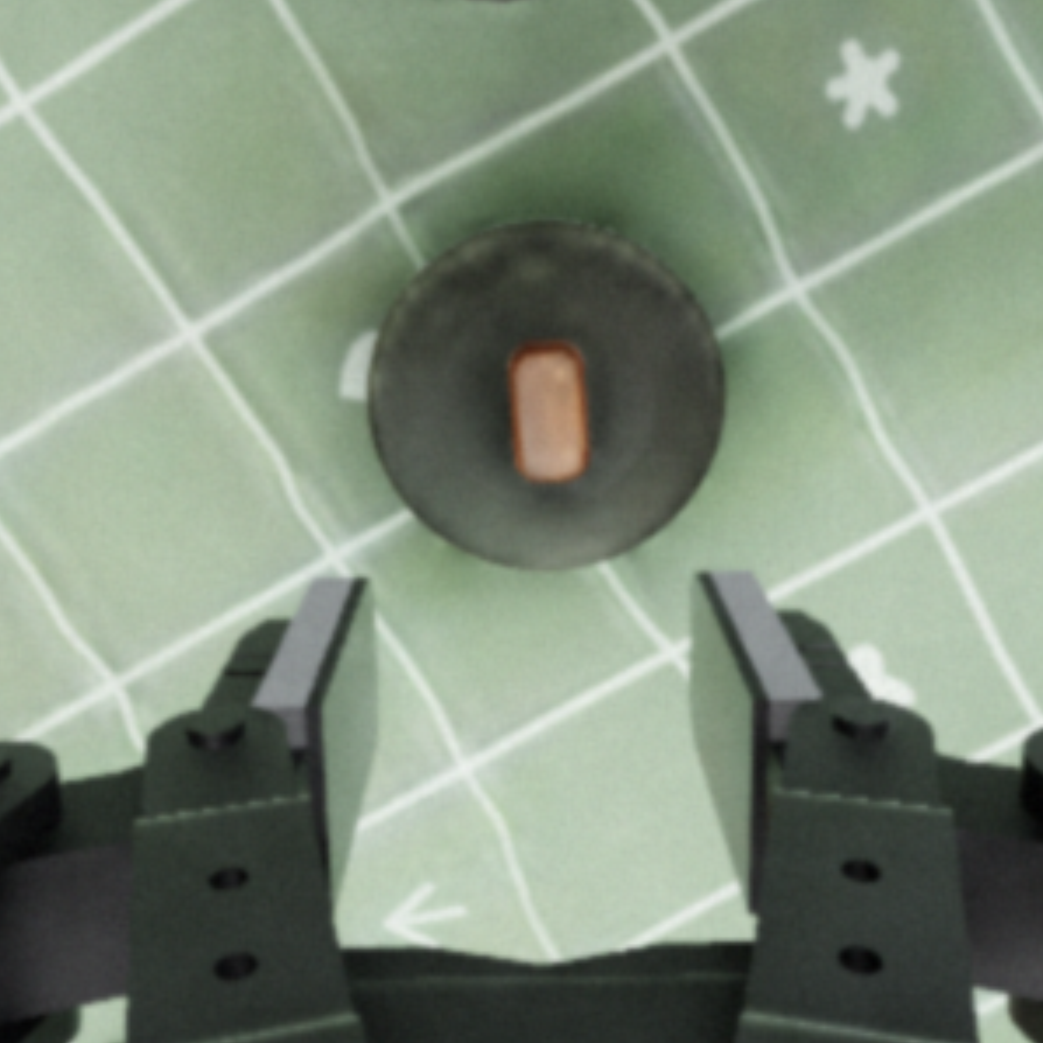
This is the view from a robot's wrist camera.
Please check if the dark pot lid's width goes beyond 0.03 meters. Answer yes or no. yes
